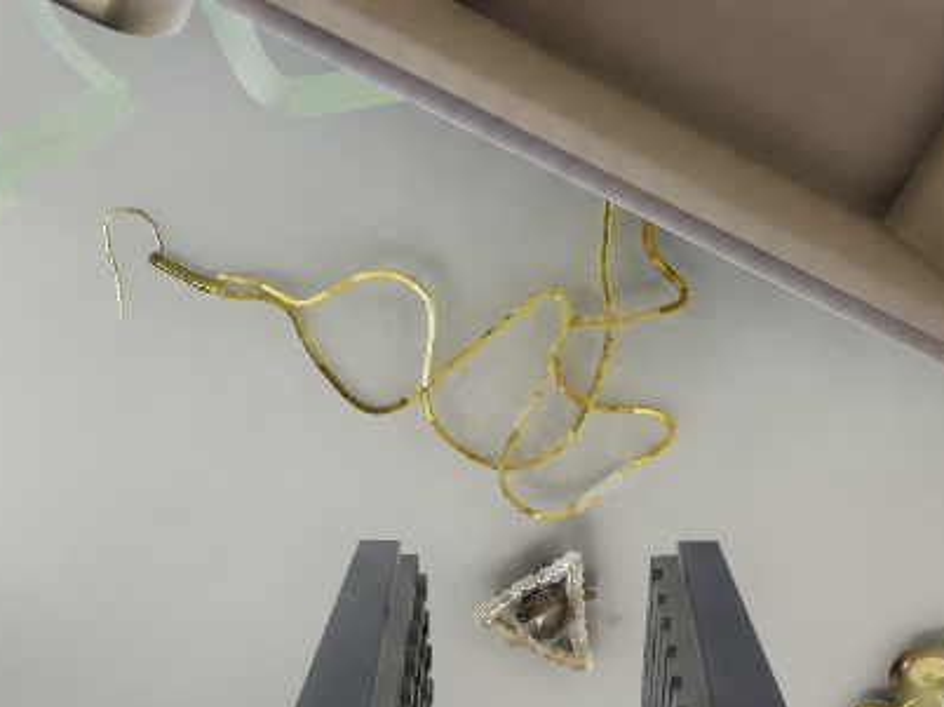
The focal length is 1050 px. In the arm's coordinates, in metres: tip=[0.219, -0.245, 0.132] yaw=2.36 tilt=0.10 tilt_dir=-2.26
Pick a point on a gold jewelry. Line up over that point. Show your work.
Gold jewelry: at (646, 231)
Where the gripper would land: (538, 438)
Gap right in the image: about 0.016 m
Gap up in the image: about 0.035 m
Image right, in the arm's axes = (cos(yaw), sin(yaw)) = (cos(2.36), sin(2.36)) = (-0.710, 0.704)
Image up, in the arm's axes = (-sin(yaw), cos(yaw)) = (-0.704, -0.710)
Move = gap right * image right + gap up * image up = 0.016 * (-0.710, 0.704) + 0.035 * (-0.704, -0.710) = (-0.036, -0.014) m
Target = tip + move = (0.219, -0.245) + (-0.036, -0.014) = (0.183, -0.259) m
Length of the move = sqrt((-0.036)^2 + (-0.014)^2) = 0.039 m
Lined up before moving (within 0.02 m)? 0.039 >= 0.02, so no
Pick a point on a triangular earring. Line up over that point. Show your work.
Triangular earring: at (553, 614)
Where the gripper would land: (538, 438)
Gap right in the image: about 0.003 m
Gap up in the image: about -0.028 m
Image right, in the arm's axes = (cos(yaw), sin(yaw)) = (cos(2.36), sin(2.36)) = (-0.710, 0.704)
Image up, in the arm's axes = (-sin(yaw), cos(yaw)) = (-0.704, -0.710)
Move = gap right * image right + gap up * image up = 0.003 * (-0.710, 0.704) + (-0.028) * (-0.704, -0.710) = (0.018, 0.022) m
Target = tip + move = (0.219, -0.245) + (0.018, 0.022) = (0.237, -0.223) m
Length of the move = sqrt(0.018^2 + 0.022^2) = 0.028 m
Lined up before moving (within 0.02 m)? 0.028 >= 0.02, so no
